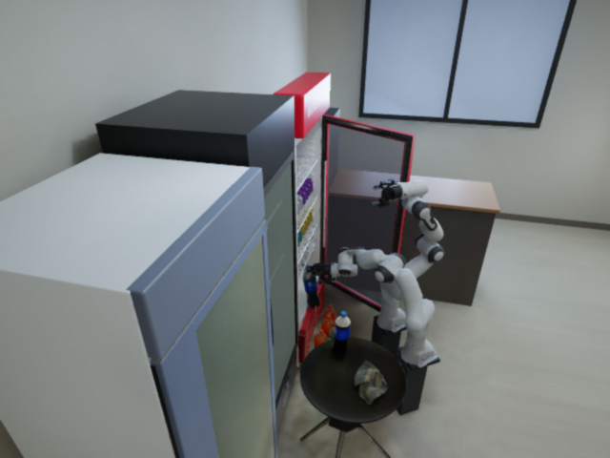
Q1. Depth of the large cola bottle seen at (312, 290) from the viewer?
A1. 2.81 metres

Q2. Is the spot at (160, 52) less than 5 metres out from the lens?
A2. Yes

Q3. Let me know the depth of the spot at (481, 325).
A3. 3.36 metres

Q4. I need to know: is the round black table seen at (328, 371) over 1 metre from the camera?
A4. Yes

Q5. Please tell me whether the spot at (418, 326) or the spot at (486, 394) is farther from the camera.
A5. The spot at (486, 394)

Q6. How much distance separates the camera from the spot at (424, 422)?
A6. 2.60 metres

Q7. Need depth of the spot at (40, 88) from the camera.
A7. 1.36 metres

